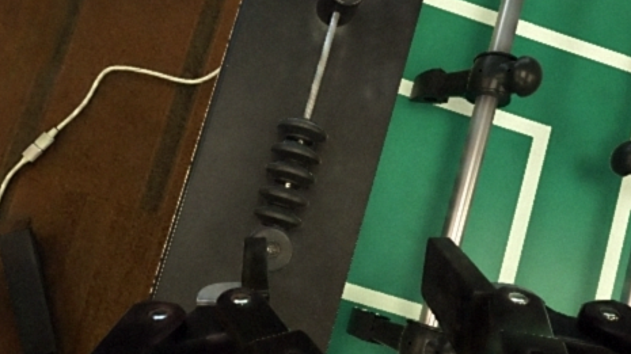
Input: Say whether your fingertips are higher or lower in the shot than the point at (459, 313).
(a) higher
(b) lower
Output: a
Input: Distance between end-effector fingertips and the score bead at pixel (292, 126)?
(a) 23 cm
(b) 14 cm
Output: b
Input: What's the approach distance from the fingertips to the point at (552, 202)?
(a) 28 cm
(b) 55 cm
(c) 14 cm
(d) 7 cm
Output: a
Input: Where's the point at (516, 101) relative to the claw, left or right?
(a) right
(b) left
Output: a
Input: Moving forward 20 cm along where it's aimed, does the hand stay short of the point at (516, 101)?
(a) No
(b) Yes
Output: b
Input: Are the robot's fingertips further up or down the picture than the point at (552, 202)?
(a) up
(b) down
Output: b
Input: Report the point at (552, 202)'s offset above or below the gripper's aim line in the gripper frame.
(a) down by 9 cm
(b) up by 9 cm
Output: a
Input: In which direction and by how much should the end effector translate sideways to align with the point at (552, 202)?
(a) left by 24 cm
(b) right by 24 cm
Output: b
